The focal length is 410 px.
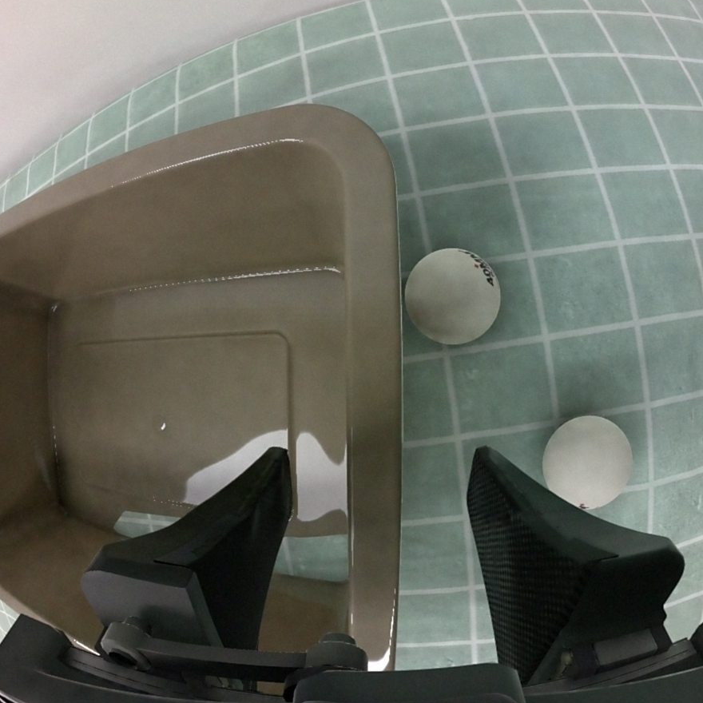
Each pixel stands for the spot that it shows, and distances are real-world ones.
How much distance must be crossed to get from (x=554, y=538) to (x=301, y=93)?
0.25m

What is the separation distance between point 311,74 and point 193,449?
0.761 feet

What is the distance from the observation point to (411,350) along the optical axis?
190 millimetres

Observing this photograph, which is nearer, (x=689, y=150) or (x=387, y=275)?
(x=387, y=275)

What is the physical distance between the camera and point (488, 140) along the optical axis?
0.599ft

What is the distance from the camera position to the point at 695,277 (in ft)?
0.50

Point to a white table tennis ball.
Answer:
(589,472)

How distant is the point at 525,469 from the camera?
0.17 metres

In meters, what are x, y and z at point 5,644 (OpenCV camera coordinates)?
(-0.064, 0.053, 0.042)

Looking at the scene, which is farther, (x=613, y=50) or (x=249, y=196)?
(x=613, y=50)

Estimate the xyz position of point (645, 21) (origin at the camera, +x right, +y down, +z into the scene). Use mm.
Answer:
(189, -216, 154)

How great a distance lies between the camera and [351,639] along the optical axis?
1.81 inches

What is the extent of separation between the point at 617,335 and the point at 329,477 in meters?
0.16

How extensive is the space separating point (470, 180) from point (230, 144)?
0.12 metres

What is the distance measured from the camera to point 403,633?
185 mm

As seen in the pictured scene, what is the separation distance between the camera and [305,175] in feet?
0.42

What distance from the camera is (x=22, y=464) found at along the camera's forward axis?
0.743 ft
